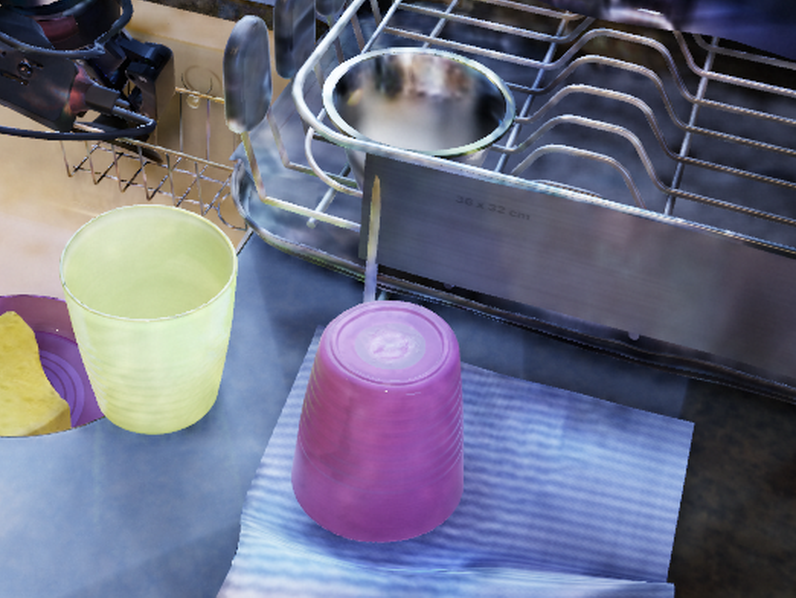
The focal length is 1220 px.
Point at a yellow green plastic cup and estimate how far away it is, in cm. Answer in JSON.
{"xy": [127, 327], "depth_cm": 50.5}
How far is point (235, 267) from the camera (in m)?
0.53
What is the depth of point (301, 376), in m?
0.59
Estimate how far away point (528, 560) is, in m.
0.50
